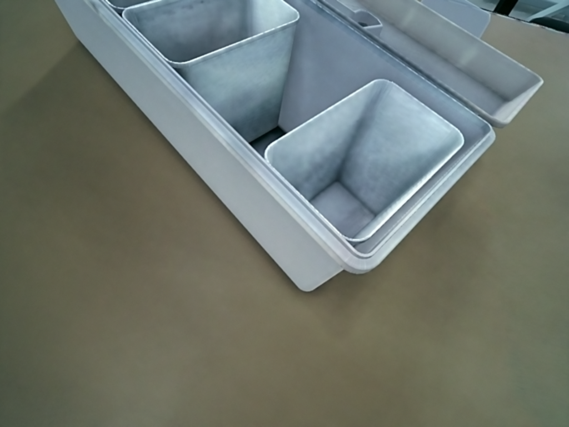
[request] Depth to the point at (x=170, y=252), please.
[reply] 183 millimetres
[request] Guess how far the point at (x=430, y=337) is from the lens.
[reply] 179 millimetres
[request] Find the depth of the point at (x=93, y=207).
[reply] 191 millimetres
[request] Which one is farther, camera-wise: the point at (x=457, y=109) or the point at (x=195, y=3)?
[reply] the point at (x=195, y=3)
[request] I'd like to know the distance between the point at (x=457, y=109) and the point at (x=170, y=252).
[reply] 190 millimetres
